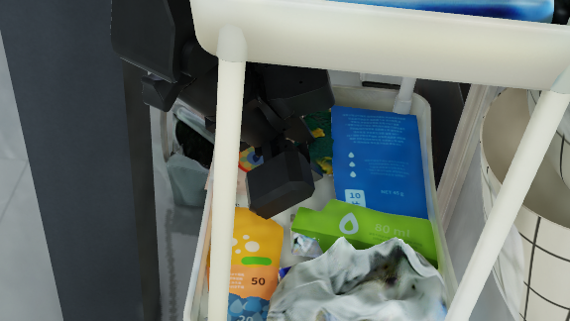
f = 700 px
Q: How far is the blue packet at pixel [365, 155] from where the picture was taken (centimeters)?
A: 75.4
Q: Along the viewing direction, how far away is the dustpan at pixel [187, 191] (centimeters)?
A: 153.4
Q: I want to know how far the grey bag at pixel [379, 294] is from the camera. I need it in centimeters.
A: 59.8
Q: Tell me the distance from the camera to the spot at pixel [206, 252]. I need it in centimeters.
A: 64.2
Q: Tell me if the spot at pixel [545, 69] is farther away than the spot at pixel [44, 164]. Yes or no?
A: no
